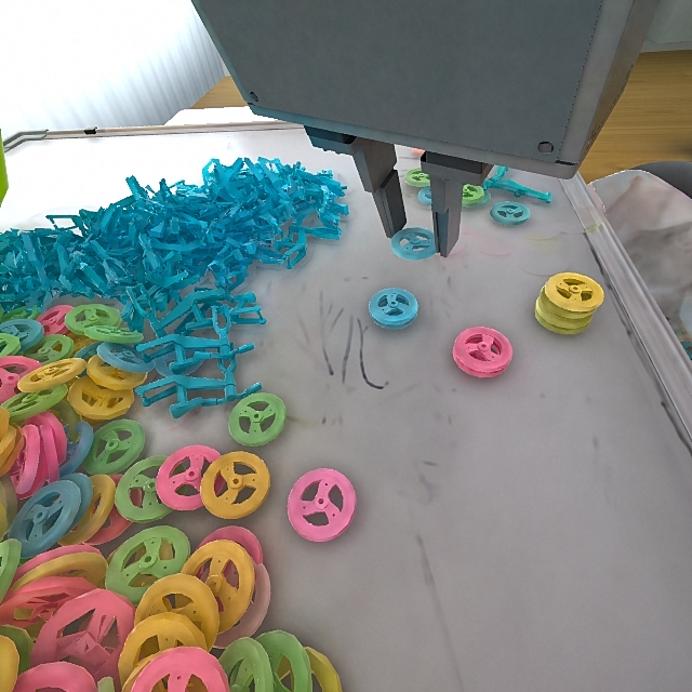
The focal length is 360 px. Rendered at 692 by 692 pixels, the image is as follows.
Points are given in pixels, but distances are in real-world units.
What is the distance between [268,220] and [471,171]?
0.17 meters

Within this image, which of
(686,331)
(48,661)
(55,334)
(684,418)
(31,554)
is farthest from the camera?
(686,331)

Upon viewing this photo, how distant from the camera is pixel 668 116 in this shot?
1.46 meters

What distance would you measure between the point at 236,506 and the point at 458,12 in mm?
185

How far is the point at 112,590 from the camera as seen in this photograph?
13.3 centimetres

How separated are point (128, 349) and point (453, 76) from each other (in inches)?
8.43

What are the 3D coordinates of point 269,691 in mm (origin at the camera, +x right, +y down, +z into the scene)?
(-24, 107, 110)

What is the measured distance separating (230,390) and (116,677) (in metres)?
0.12

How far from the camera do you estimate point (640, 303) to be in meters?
0.22

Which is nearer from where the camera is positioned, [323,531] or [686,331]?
[323,531]

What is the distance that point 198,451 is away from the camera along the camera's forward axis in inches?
6.83

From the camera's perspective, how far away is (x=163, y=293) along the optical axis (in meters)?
0.24

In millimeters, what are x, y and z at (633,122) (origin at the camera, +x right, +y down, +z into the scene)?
(1170, -910, 1453)

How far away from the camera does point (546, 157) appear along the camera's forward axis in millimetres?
111

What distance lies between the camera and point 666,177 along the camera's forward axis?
1110 millimetres

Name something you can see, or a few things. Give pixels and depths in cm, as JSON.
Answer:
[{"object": "blue wheel", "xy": [409, 236], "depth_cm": 22.6}, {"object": "green wheel", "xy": [118, 580], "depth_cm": 13.7}, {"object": "pink wheel", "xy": [198, 661], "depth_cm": 10.9}, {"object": "yellow disc", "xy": [233, 612], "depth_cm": 13.0}]

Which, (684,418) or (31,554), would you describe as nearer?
(31,554)

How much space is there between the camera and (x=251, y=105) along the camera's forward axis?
0.567 ft
